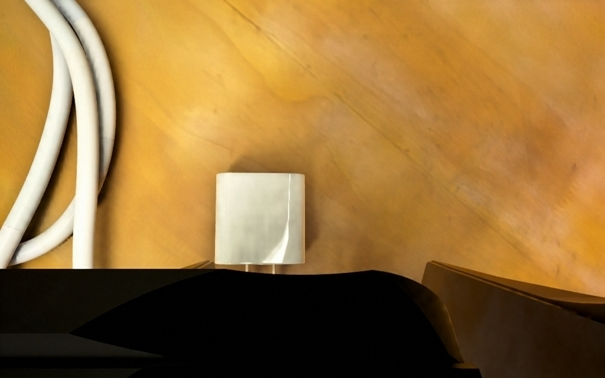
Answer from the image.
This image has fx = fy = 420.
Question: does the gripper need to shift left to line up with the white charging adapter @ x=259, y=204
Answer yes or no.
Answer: Yes.

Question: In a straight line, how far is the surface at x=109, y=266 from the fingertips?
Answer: Around 5.0 in.

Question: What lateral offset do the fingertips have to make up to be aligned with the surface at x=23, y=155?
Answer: Left by 5.8 in.

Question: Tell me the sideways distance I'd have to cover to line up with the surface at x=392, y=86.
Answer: Right by 1.7 in.

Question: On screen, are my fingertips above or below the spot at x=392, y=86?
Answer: Below.

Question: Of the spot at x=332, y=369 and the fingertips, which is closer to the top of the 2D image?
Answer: The fingertips.

